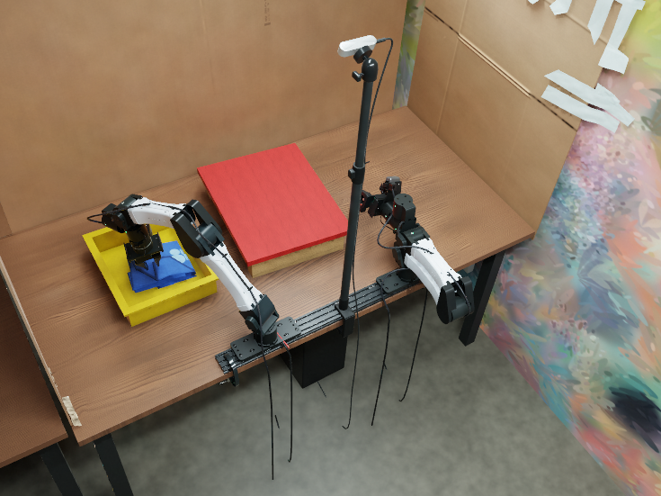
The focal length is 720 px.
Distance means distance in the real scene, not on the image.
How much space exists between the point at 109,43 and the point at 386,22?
0.994 metres

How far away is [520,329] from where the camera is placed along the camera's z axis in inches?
111.93

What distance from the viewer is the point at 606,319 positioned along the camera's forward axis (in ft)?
7.780

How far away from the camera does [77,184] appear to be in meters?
2.360

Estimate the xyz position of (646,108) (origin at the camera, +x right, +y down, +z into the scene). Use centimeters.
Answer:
(87.1, -38.5, 194.0)

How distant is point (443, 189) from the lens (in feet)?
8.553

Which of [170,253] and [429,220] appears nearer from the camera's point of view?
[170,253]

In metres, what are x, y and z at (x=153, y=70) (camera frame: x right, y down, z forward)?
(-0.539, -0.540, 2.242)

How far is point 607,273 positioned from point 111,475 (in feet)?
5.524

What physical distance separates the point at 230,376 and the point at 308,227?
0.537 metres

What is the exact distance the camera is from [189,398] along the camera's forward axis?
2810 millimetres

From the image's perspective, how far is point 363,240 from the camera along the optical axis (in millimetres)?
2413

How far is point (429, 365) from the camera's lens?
2.960 meters

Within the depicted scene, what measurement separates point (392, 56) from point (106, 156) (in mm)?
1109

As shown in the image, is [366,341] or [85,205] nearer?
[85,205]

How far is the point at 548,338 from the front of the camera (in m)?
2.699
